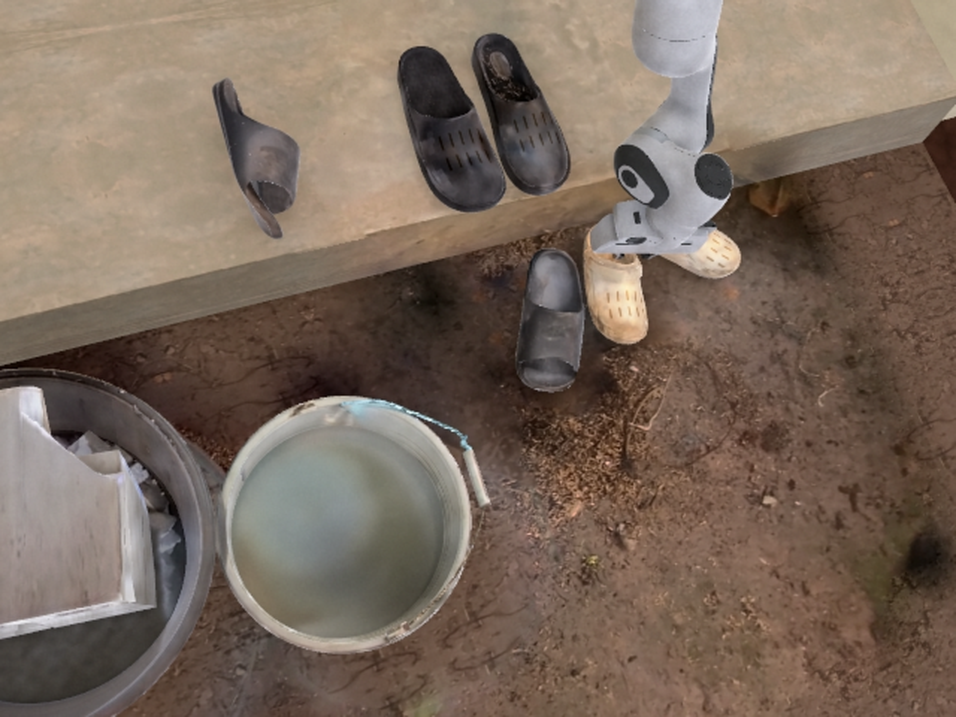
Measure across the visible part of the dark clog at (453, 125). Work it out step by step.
Actual size ≈ 11.5 cm
Opposite edges: (412, 144), (479, 115)
Apparent size = √((479 - 412)² + (144 - 115)²) = 73 px
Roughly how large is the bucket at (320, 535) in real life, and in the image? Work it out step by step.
Actual size ≈ 31.8 cm
Opposite edges: (285, 640), (401, 409)
Apparent size = √((401 - 285)² + (640 - 409)²) = 258 px
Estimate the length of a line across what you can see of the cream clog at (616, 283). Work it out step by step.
Actual size ≈ 9.5 cm
Opposite edges: (585, 287), (640, 281)
Apparent size = √((640 - 585)² + (287 - 281)²) = 55 px
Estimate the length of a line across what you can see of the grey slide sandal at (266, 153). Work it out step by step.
Actual size ≈ 10.2 cm
Opposite edges: (231, 164), (298, 145)
Apparent size = √((298 - 231)² + (164 - 145)²) = 70 px
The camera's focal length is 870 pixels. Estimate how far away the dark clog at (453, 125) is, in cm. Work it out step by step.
Depth = focal length · actual size / apparent size = 870 · 11.5 / 73 = 137.1 cm
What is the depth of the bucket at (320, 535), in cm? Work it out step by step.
Depth = focal length · actual size / apparent size = 870 · 31.8 / 258 = 107.2 cm
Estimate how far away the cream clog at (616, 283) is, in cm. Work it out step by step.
Depth = focal length · actual size / apparent size = 870 · 9.5 / 55 = 150.3 cm
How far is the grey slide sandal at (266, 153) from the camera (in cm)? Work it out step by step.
Depth = focal length · actual size / apparent size = 870 · 10.2 / 70 = 126.8 cm
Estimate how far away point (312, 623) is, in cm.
112.0
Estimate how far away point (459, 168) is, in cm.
133.4
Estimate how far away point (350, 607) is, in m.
1.138
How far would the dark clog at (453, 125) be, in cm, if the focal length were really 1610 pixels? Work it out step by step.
Depth = focal length · actual size / apparent size = 1610 · 11.5 / 73 = 253.6 cm
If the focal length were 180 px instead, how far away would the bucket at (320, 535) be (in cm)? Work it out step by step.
Depth = focal length · actual size / apparent size = 180 · 31.8 / 258 = 22.2 cm
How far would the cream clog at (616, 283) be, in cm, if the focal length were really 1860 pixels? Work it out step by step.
Depth = focal length · actual size / apparent size = 1860 · 9.5 / 55 = 321.3 cm
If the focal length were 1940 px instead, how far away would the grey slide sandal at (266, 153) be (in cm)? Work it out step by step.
Depth = focal length · actual size / apparent size = 1940 · 10.2 / 70 = 282.7 cm
